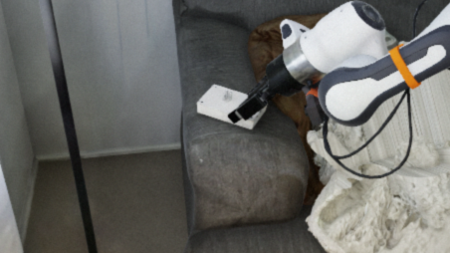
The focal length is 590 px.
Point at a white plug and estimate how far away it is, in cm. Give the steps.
Pixel: (215, 106)
Opposite edges: (216, 118), (226, 87)
Span in the image = √((226 − 216)² + (118 − 87)²) = 33 px
Real span ≈ 6.6 cm
Depth = focal length × real span ÷ span in the image = 590 × 6.6 ÷ 33 = 118.0 cm
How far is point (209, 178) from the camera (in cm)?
114.2
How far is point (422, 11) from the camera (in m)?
1.593
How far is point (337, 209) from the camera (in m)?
1.254
